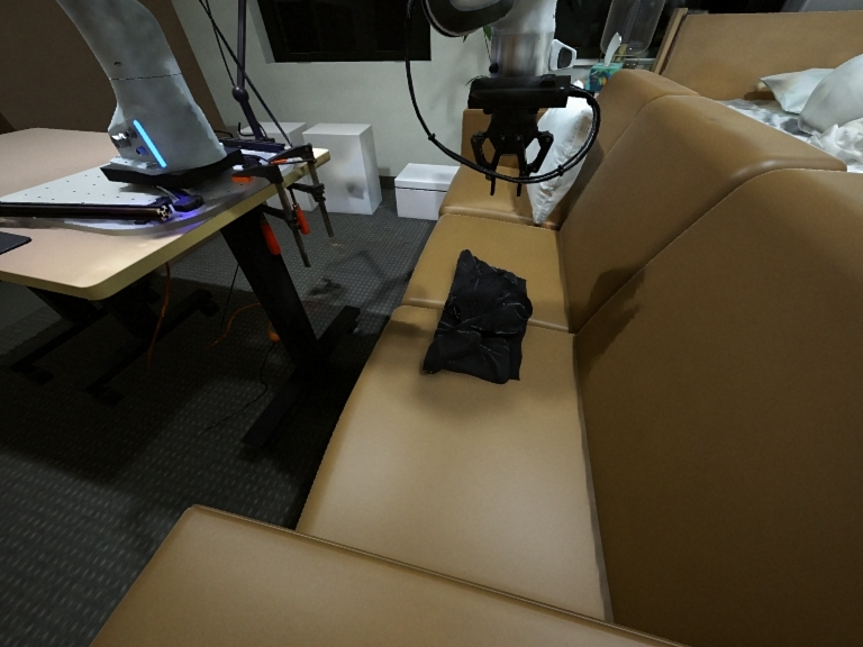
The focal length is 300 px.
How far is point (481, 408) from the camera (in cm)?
61.7
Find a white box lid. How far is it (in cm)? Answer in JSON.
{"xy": [436, 180], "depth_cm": 199.5}
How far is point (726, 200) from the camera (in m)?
0.492
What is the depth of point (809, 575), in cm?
25.3
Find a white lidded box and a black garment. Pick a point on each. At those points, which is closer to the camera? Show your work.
White lidded box: at (430, 206), depth ≈ 208.8 cm
Black garment: at (488, 307), depth ≈ 77.6 cm
Comparison: 77.6 < 208.8
Answer: black garment
